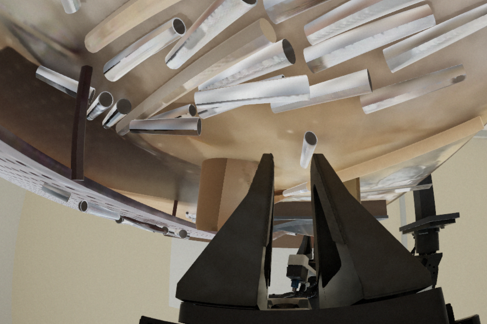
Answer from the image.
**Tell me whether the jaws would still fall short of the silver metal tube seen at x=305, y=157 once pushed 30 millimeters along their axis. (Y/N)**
N.

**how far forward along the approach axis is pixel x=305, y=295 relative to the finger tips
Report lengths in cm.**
0.6 centimeters.

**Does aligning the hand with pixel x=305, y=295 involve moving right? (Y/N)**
Y.

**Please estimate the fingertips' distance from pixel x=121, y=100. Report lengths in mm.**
91 millimeters.

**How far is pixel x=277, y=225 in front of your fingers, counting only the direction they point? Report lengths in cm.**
5.5 centimeters.

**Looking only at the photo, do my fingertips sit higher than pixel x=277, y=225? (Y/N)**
Y.

